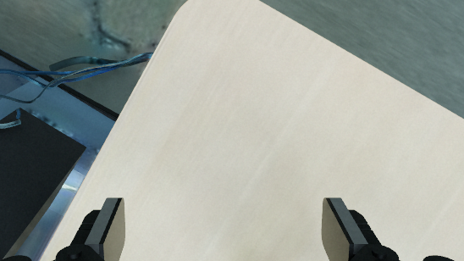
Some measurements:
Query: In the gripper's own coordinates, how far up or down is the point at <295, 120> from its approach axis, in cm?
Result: 3.9cm down.
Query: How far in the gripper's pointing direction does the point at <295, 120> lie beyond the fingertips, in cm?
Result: Roughly 24.9cm.
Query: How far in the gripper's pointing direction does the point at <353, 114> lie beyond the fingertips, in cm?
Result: Roughly 24.9cm.
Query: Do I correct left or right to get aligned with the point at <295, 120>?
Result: Right.
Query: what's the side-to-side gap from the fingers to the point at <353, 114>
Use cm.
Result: 13.7cm right.
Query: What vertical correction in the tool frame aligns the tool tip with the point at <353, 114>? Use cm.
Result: 3.2cm down.
